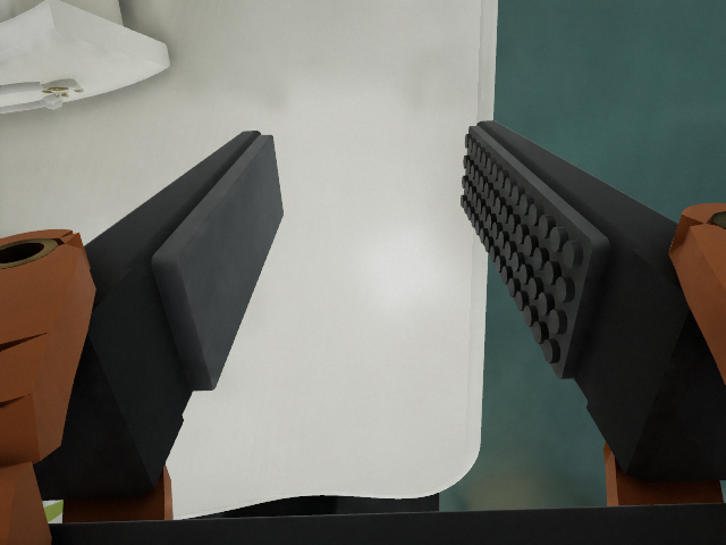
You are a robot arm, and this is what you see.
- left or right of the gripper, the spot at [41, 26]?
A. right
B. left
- B.
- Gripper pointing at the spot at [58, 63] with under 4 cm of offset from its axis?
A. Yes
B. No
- B.
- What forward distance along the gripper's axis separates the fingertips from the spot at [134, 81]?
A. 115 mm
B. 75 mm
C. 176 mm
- B.
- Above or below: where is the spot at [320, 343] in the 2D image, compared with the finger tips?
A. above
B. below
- B.
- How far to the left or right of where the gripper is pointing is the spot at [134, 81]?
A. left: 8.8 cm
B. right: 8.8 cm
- A.
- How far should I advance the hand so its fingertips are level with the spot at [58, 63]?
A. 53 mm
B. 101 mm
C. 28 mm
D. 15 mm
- C.
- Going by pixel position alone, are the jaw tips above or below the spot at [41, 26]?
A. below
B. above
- A.
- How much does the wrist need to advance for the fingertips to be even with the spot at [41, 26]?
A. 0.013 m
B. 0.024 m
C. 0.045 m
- A.
